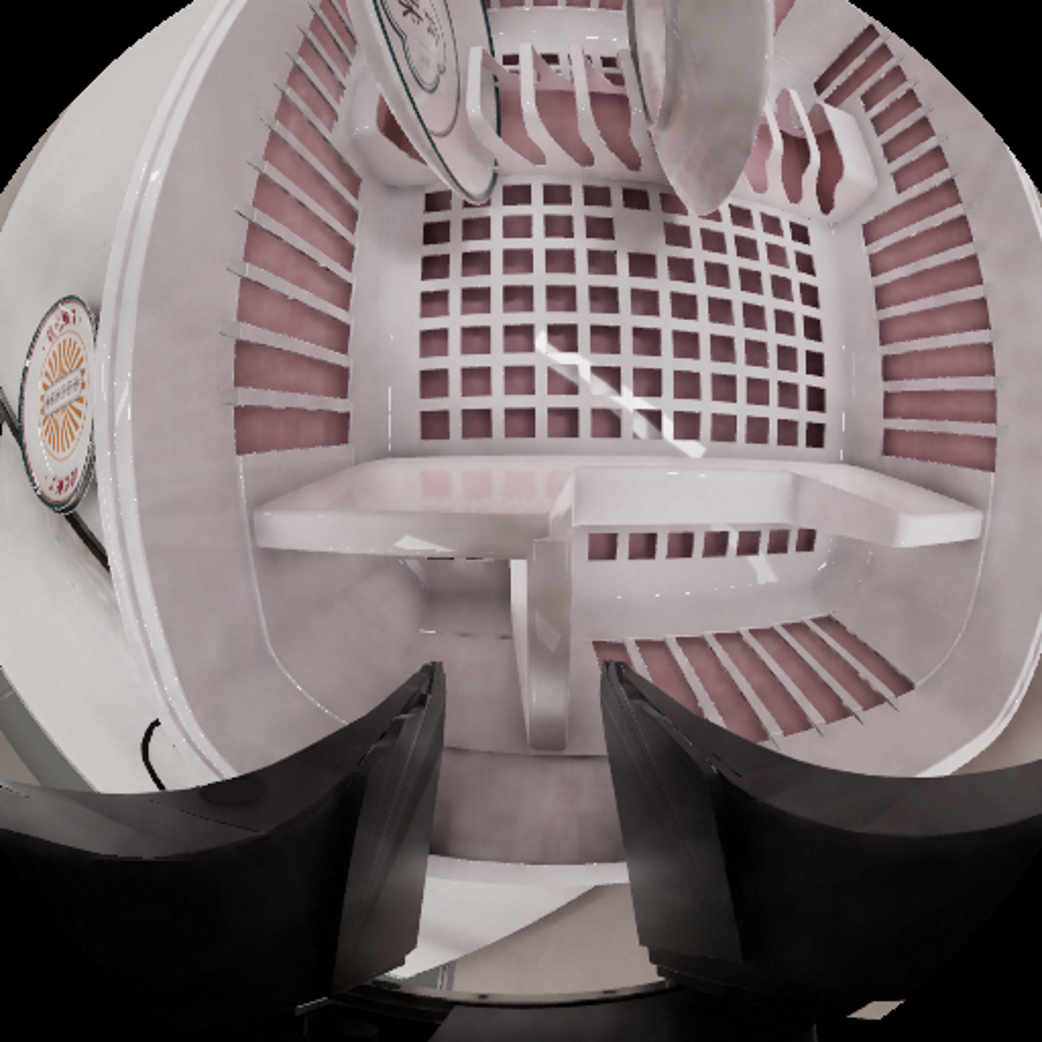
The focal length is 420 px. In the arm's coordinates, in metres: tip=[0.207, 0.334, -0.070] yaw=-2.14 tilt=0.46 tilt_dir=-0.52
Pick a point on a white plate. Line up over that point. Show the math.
White plate: at (47, 460)
Going straight down, the gripper lands at: (527, 633)
Error right in the picture ≈ -0.423 m
Error up in the picture ≈ 0.064 m
Picture right, in the arm's axes = (cos(yaw), sin(yaw)) = (cos(-2.14), sin(-2.14)) = (-0.539, -0.842)
Picture up, in the arm's axes = (-sin(yaw), cos(yaw)) = (0.842, -0.539)
Move = error right × picture right + error up × picture up = -0.423 × (-0.539, -0.842) + 0.064 × (0.842, -0.539) = (0.282, 0.322) m
New position = tip + move = (0.207, 0.334) + (0.282, 0.322) = (0.489, 0.656) m
Length of the move = √(0.282² + 0.322²) = 0.428 m
Lined up already (within 0.02 m)? 0.428 ≥ 0.02, so no
